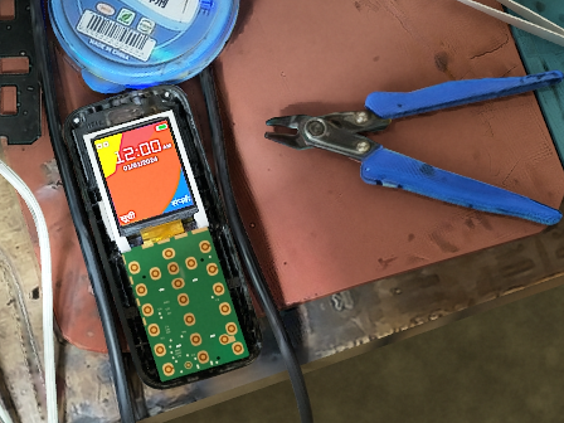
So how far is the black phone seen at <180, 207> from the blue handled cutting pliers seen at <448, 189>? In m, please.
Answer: 0.103 m
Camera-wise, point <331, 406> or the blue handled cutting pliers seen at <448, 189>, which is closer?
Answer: the blue handled cutting pliers seen at <448, 189>
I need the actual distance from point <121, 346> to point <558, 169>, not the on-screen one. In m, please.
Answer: 0.182 m
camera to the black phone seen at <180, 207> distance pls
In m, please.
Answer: 0.886 m
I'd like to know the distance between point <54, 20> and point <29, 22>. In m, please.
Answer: 0.014 m
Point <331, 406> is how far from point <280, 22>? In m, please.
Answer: 0.829 m
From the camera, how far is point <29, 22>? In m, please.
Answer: 0.919 m
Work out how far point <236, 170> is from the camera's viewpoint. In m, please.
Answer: 0.908 m
